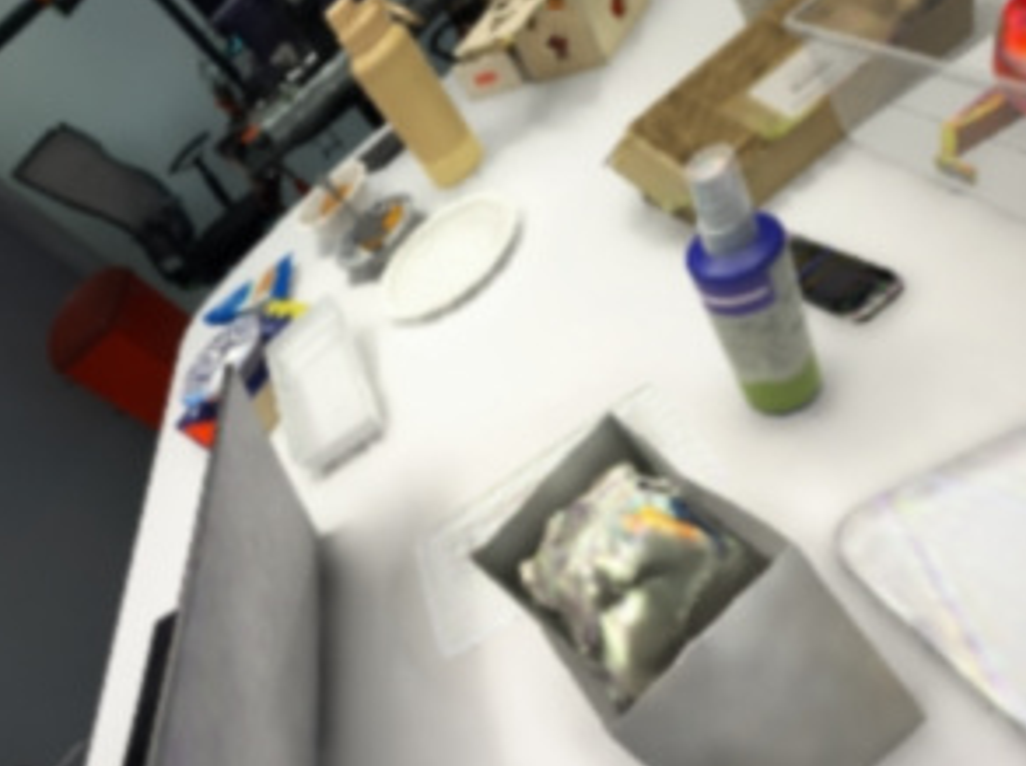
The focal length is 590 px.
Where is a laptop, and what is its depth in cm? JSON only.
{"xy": [194, 746], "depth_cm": 28.2}
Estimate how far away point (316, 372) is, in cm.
72.9
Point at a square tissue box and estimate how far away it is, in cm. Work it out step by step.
Pixel: (730, 659)
Opposite edges: (605, 727), (790, 542)
Apparent span = sqrt((790 - 605)**2 + (727 - 542)**2) = 262 px
Physical span ~ 10.6 cm
Depth = focal length * physical span / apparent span = 590 * 10.6 / 262 = 23.9 cm
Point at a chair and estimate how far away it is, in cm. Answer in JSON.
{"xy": [267, 225], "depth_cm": 240.2}
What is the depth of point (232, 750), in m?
0.323
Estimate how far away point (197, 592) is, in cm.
31.5
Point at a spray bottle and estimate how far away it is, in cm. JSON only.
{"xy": [730, 253], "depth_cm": 30.9}
